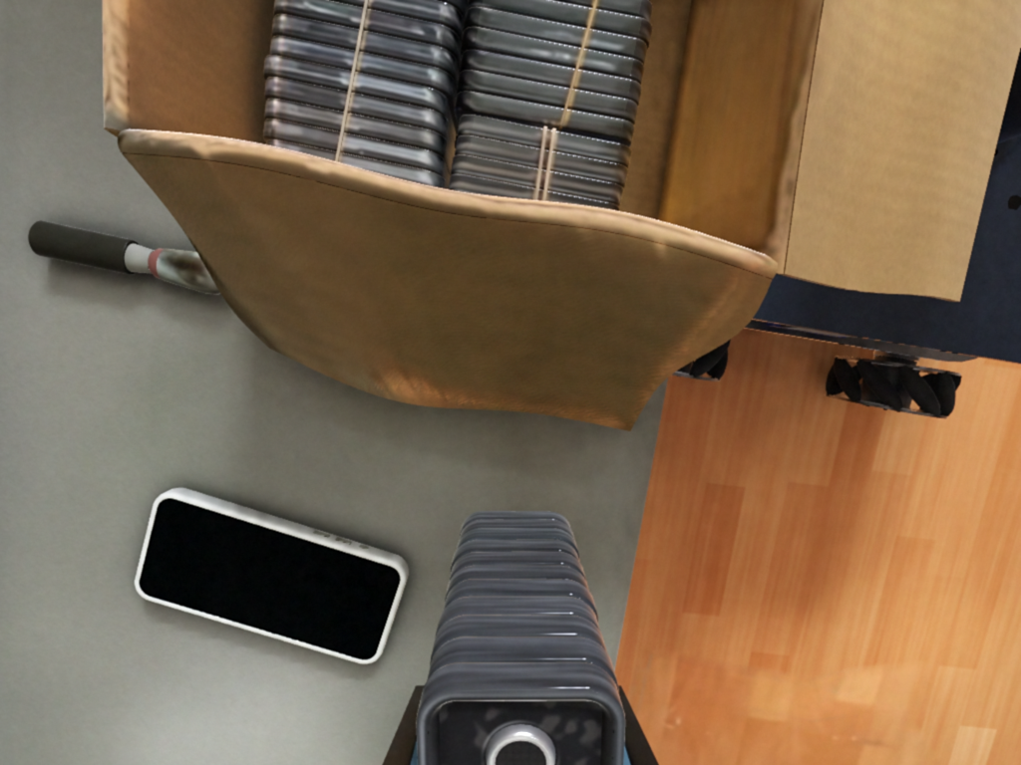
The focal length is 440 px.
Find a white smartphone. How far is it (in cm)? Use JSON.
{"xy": [195, 530], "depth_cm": 28.5}
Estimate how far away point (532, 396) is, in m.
0.219
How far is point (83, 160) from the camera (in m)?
0.264
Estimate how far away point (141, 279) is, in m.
0.274
